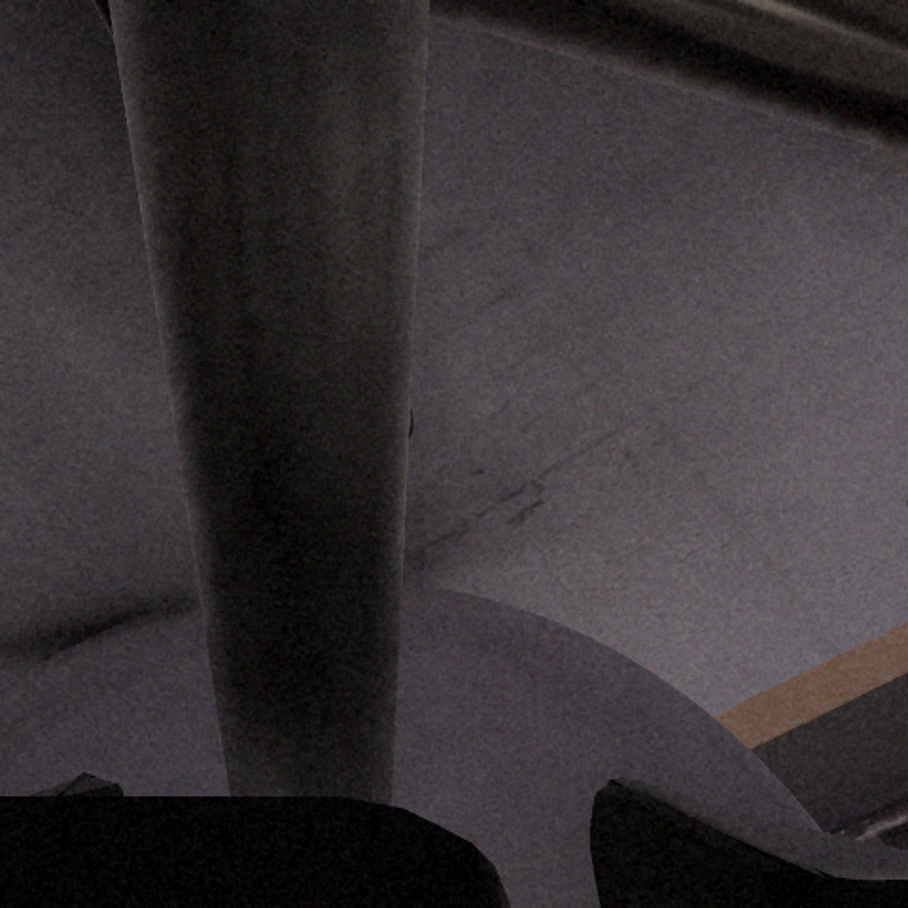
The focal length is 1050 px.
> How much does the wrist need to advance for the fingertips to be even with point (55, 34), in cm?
roughly 5.9 cm
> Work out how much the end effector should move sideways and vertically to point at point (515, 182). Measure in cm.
2.9 cm to the right and 5.1 cm up
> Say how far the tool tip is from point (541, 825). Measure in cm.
roughly 9.0 cm
